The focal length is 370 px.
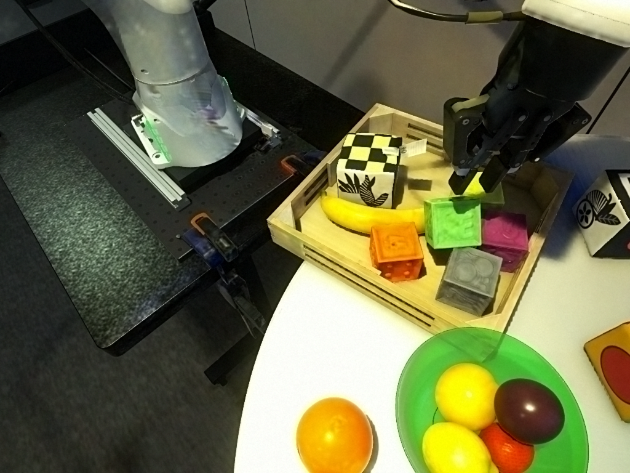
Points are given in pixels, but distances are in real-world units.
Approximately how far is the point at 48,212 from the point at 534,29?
73.6 centimetres

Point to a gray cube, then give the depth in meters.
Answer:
(462, 285), 0.403 meters

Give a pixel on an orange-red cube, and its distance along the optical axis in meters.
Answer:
(395, 258), 0.429 meters

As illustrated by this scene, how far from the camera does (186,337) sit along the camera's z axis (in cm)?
157.9

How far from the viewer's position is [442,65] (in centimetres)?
116.1

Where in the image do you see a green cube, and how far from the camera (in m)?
(442, 222), 0.429 m

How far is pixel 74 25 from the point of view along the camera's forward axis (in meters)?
0.881

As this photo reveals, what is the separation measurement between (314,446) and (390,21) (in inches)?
49.97

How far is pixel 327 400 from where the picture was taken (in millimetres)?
352

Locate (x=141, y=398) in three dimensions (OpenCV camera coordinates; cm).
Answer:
(-67.7, 63.2, 145.1)

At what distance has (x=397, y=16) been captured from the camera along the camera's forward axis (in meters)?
1.174

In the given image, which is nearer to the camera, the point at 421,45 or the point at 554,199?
the point at 554,199

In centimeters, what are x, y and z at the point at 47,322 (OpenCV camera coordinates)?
(-120.8, 38.7, 167.2)

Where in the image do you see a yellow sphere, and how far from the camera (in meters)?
(459, 404), 0.338 meters

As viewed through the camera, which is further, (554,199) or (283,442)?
(554,199)

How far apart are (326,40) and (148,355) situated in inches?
58.08

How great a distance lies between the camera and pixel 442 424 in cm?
34.0

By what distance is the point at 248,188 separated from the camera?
0.625 m

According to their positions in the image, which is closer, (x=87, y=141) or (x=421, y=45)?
(x=87, y=141)

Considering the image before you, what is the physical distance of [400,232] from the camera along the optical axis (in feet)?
1.485

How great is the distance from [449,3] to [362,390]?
1.073 m

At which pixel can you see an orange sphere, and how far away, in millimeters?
(328,448), 315 millimeters
